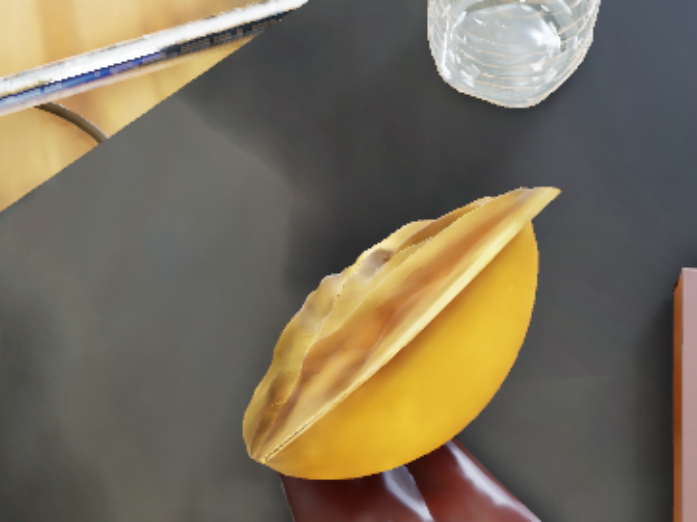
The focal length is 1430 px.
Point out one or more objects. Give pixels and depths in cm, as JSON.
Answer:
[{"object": "crumpled golden-brown wrapper", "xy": [443, 355], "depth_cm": 43.0}]

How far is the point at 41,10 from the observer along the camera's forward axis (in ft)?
3.559

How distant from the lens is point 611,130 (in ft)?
1.784

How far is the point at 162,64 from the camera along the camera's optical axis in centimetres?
95.4

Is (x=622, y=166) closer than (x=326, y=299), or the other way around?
(x=326, y=299)

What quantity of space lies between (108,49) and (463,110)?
1.490 feet

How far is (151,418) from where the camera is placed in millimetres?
508

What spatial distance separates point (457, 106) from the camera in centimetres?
55.0

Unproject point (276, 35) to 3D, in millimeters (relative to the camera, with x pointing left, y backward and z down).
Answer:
(29, -565, -90)

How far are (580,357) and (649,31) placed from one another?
0.135m

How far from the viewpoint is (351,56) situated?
0.560 m

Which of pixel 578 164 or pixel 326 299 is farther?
pixel 578 164

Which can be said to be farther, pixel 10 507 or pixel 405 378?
pixel 10 507

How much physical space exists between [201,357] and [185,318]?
16 millimetres

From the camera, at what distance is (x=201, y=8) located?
1.080 m

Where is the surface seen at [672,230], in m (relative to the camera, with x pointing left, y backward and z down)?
(-0.117, -0.528, -0.011)

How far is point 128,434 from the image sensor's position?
1.661 feet

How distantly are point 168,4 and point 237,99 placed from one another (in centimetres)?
55.3
